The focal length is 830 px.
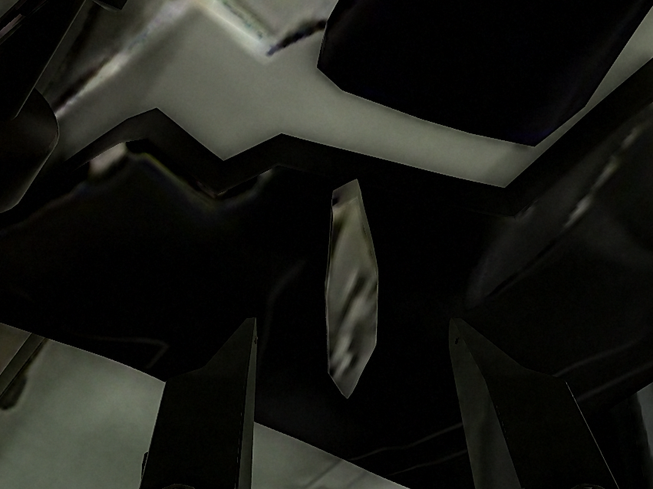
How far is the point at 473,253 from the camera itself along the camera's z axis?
0.591ft

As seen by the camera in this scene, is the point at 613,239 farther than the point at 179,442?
Yes

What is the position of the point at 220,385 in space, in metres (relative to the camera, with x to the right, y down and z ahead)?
(-0.016, 0.022, 0.126)

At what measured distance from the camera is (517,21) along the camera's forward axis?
15.4 centimetres

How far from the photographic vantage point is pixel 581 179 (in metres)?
0.169

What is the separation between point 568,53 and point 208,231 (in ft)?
0.265

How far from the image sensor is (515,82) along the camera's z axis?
0.531 feet

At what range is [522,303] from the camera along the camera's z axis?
18.9 cm

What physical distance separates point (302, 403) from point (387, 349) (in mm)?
33

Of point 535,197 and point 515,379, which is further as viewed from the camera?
point 535,197

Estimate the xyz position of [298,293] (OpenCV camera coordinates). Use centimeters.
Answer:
(-0.6, 1.1, 18.7)

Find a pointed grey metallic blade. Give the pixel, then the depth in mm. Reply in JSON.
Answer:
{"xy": [342, 277], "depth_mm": 177}

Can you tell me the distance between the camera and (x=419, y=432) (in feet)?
0.737

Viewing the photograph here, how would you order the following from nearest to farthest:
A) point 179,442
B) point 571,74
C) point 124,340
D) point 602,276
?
point 179,442
point 571,74
point 602,276
point 124,340

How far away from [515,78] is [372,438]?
0.366 feet

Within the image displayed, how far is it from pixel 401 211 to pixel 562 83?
41 mm

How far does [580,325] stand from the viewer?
194mm

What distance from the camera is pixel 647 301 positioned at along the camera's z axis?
0.191 meters
